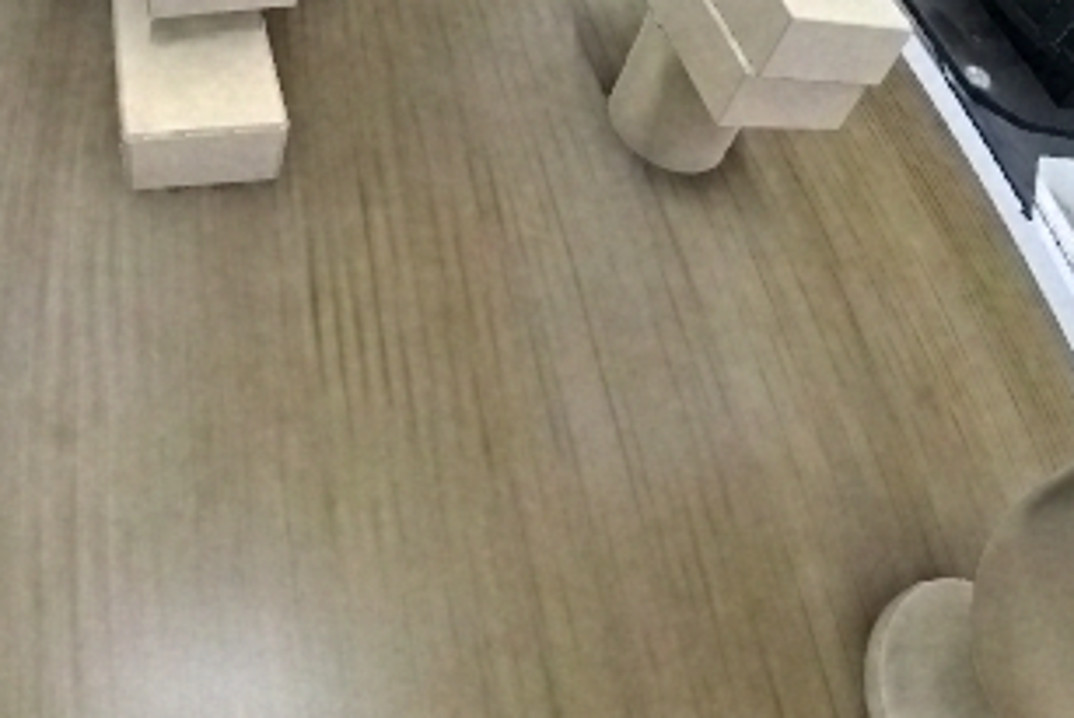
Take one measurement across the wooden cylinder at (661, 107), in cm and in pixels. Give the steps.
Actual span ≈ 2.9 cm
Opposite edges: (626, 62), (706, 167)
Span in pixels = √((706 − 626)² + (167 − 62)²) = 132 px
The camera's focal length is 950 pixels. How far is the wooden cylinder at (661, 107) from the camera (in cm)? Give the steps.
Depth = focal length × actual span / span in pixels = 950 × 2.9 / 132 = 20.9 cm
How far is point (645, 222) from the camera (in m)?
0.193
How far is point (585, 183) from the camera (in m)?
0.196
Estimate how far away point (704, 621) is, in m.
0.142
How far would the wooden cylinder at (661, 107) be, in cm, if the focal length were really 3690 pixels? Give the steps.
Depth = focal length × actual span / span in pixels = 3690 × 2.9 / 132 = 81.1 cm
